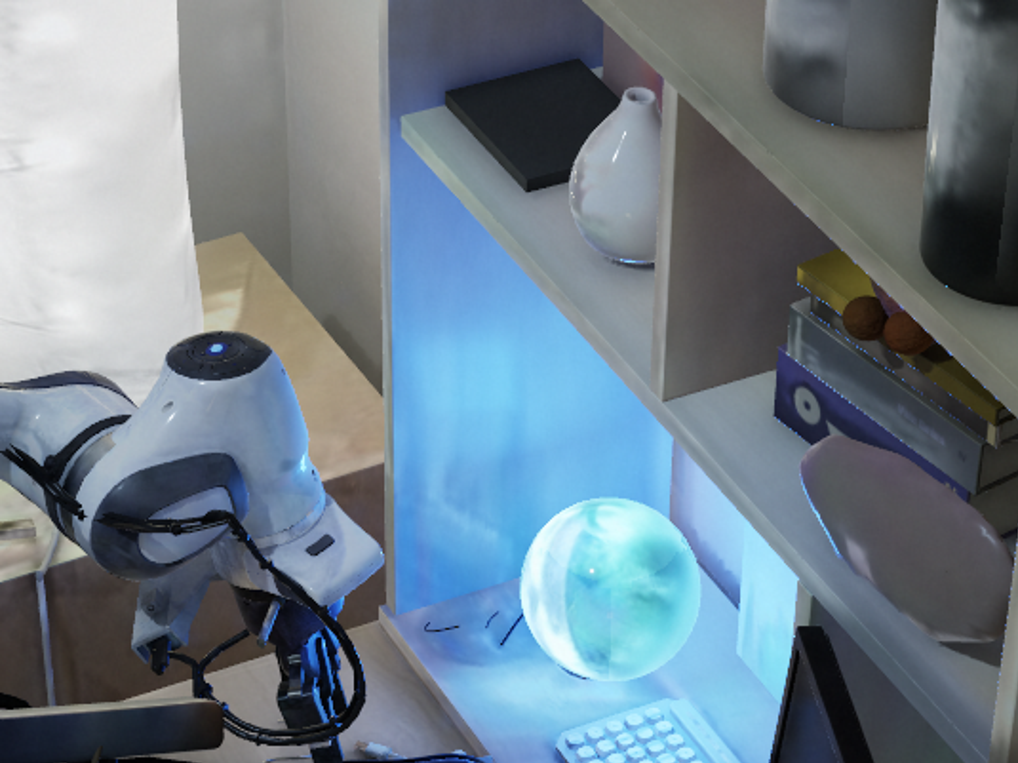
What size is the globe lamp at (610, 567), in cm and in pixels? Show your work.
True span ≈ 14.3 cm
Opposite edges: (610, 498), (610, 680)
Span in pixels = 680 - 498 = 182 px
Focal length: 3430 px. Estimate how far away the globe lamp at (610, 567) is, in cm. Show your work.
Distance = focal length · true span / span in pixels = 3430 · 14.3 / 182 = 269.5 cm
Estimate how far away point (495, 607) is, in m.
2.798
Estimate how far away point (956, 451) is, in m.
2.062
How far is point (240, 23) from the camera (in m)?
3.483
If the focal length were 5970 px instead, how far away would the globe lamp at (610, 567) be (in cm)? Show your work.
Distance = focal length · true span / span in pixels = 5970 · 14.3 / 182 = 469.1 cm
